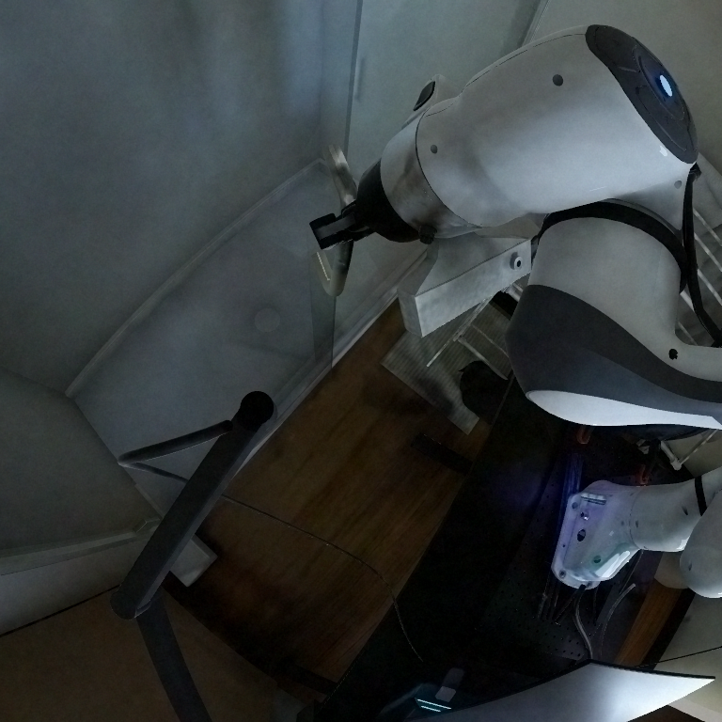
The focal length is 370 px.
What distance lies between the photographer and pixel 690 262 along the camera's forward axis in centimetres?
14.4

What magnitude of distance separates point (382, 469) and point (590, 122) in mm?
1353

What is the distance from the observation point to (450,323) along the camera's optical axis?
5.102 feet

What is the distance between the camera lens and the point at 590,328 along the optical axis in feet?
0.476

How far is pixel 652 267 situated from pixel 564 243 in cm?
5.0

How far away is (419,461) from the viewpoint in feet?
4.527

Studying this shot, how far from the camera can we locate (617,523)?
481 millimetres

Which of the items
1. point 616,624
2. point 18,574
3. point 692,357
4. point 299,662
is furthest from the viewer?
point 299,662

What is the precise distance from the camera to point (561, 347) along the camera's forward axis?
0.502 feet

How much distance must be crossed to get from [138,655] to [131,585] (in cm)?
98.4

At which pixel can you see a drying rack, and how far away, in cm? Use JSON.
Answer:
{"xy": [462, 339], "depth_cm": 115.5}

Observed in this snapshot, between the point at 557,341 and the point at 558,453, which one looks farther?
the point at 558,453

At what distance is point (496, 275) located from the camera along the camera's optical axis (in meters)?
0.277

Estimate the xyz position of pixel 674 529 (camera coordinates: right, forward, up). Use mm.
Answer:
(462, 369, -249)

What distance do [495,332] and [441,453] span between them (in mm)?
618

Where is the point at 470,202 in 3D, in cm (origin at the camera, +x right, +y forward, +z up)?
(6.0, 18.6, 8.7)

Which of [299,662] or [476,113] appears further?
[299,662]

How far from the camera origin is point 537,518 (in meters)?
0.609
